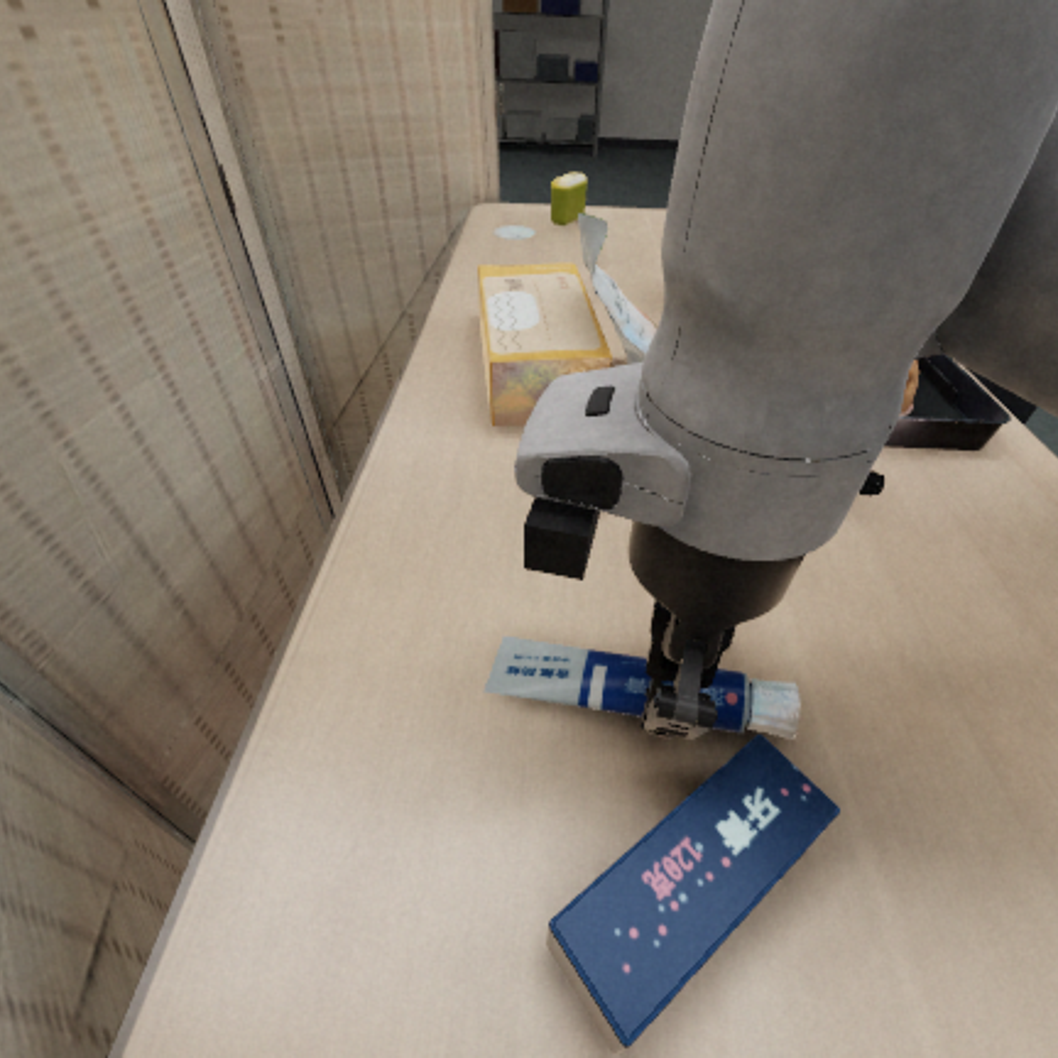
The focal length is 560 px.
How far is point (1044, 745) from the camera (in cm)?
34.3
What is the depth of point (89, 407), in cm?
52.0
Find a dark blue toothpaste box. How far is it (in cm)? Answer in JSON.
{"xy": [620, 961], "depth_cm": 22.7}
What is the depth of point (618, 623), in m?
0.400
